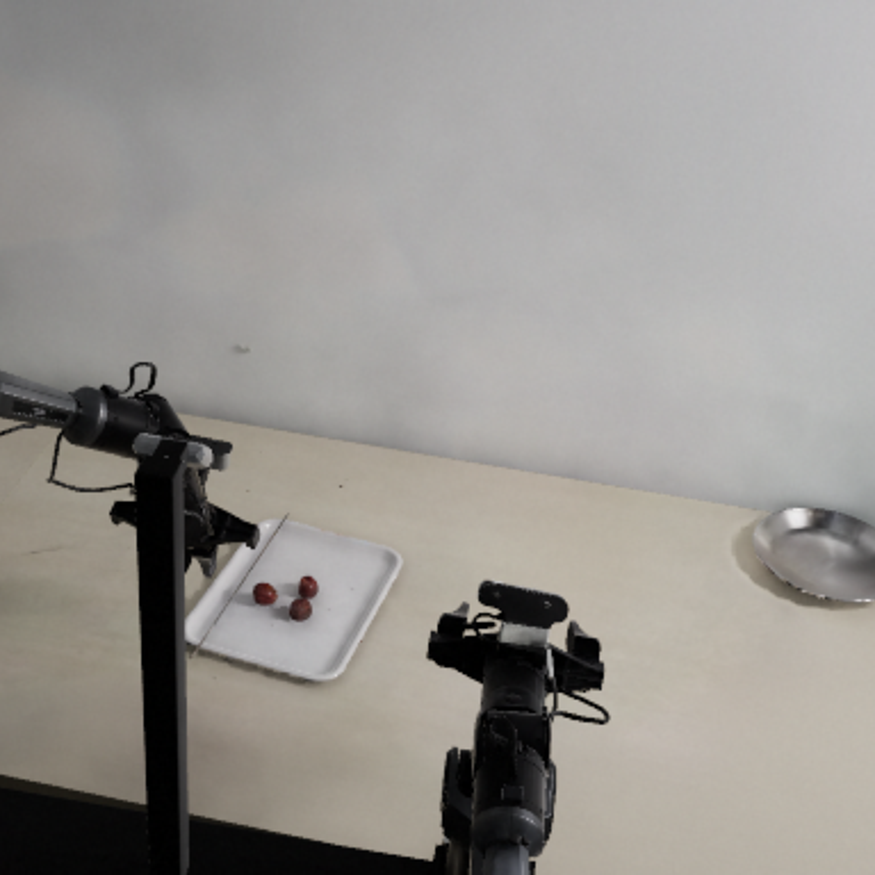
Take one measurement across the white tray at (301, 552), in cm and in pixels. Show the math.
Physical span ≈ 19.4 cm
Edges: (219, 576), (371, 620)
Apparent span = √((371 - 219)² + (620 - 576)²) = 158 px
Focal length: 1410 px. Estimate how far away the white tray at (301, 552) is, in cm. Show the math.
Distance = focal length × physical span / apparent span = 1410 × 19.4 / 158 = 173.1 cm
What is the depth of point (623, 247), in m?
1.74
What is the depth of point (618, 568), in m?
1.77
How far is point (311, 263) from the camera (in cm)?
183.4
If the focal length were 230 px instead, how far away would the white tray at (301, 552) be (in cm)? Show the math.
Distance = focal length × physical span / apparent span = 230 × 19.4 / 158 = 28.2 cm
